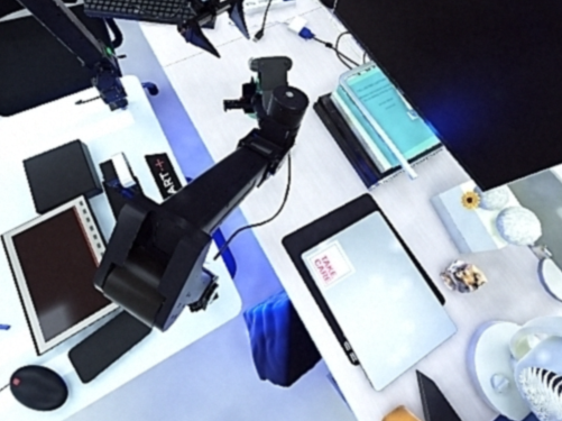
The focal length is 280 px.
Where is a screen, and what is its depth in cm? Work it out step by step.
Position in the image: (66, 232)
Endpoints: (45, 213), (81, 330)
Size in the image = sqrt((81 - 45)^2 + (330 - 213)^2) = 122 px
Actual size ≈ 28.9 cm
Distance = focal length * actual size / size in the image = 280 * 28.9 / 122 = 66.3 cm
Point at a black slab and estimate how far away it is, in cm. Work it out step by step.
Position in the image: (118, 337)
Endpoints: (97, 329), (119, 357)
Size in the image = sqrt((119 - 97)^2 + (357 - 329)^2) = 36 px
Actual size ≈ 7.9 cm
Distance = focal length * actual size / size in the image = 280 * 7.9 / 36 = 61.4 cm
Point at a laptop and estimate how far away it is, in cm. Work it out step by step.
Position in the image: (350, 268)
Endpoints: (337, 324), (421, 274)
Size in the image = sqrt((421 - 337)^2 + (324 - 274)^2) = 98 px
Actual size ≈ 23.1 cm
Distance = focal length * actual size / size in the image = 280 * 23.1 / 98 = 66.0 cm
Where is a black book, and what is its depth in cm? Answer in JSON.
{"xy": [341, 122], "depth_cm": 75.0}
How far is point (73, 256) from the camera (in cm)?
64.3
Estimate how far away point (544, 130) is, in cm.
41.1
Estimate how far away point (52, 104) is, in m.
0.824
